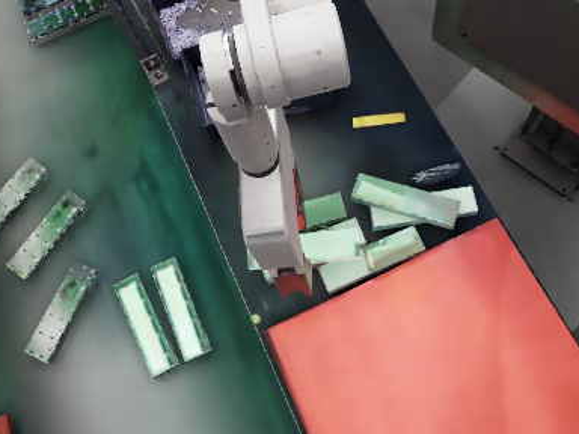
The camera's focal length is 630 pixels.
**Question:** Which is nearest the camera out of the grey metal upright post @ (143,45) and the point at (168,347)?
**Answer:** The point at (168,347).

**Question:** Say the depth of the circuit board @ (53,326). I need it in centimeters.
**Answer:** 98.2 cm.

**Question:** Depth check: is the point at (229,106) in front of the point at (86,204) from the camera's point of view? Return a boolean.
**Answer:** True

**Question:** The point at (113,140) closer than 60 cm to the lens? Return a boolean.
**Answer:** False

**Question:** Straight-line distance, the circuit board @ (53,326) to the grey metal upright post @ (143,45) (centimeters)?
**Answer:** 49.5 cm.

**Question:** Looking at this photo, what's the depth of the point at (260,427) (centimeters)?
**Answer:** 91.2 cm.

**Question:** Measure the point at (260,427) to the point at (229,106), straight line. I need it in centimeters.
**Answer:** 57.8 cm.

